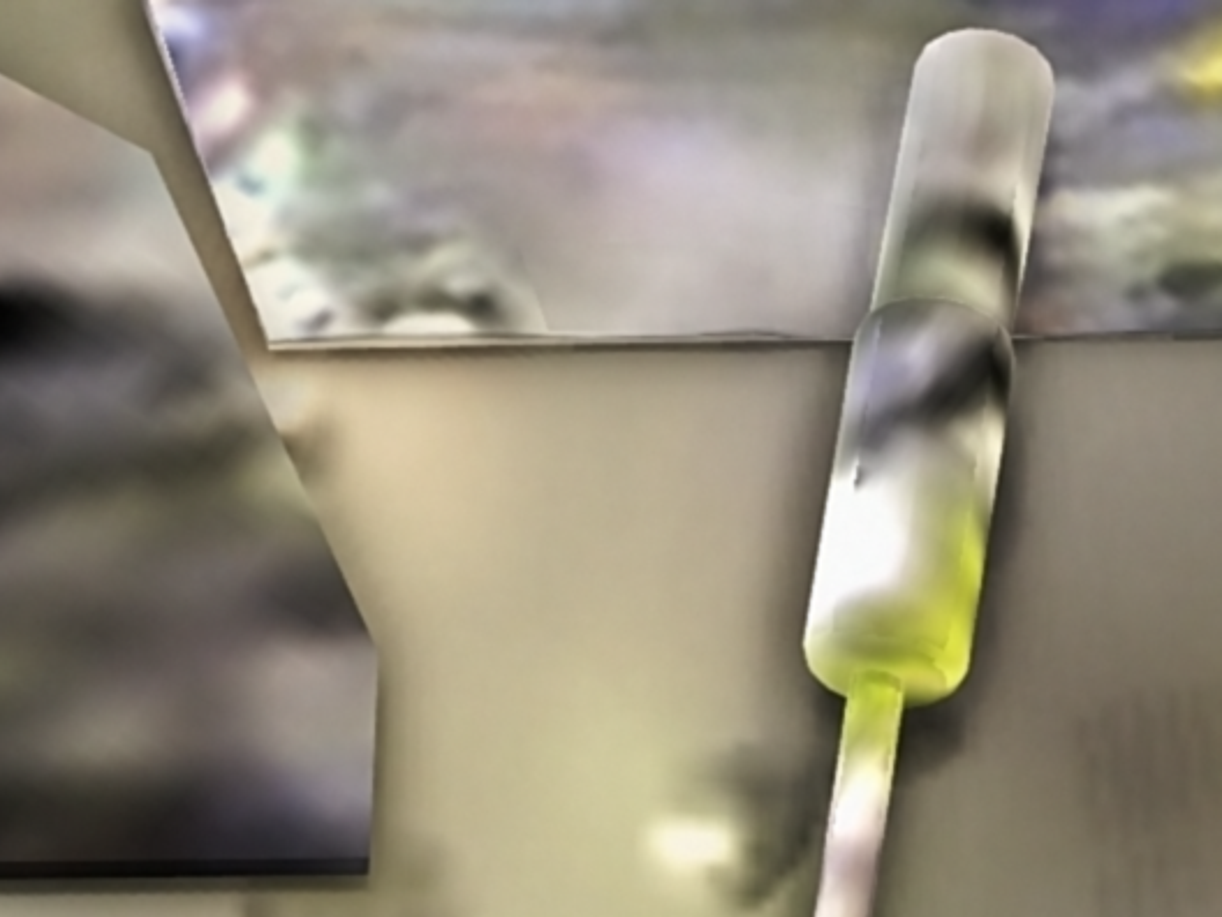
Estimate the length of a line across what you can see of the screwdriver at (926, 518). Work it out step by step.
Actual size ≈ 1.8 cm
Opposite edges: (827, 502), (988, 528)
Apparent size = √((988 − 827)² + (528 − 502)²) = 163 px
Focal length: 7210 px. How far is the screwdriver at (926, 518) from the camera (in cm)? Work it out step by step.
Distance from the camera = focal length × actual size / apparent size = 7210 × 1.8 / 163 = 79.6 cm
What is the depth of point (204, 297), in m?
0.81
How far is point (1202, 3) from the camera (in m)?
0.83
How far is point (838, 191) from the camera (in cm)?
81.8
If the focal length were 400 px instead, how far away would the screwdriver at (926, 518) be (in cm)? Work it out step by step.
Distance from the camera = focal length × actual size / apparent size = 400 × 1.8 / 163 = 4.4 cm
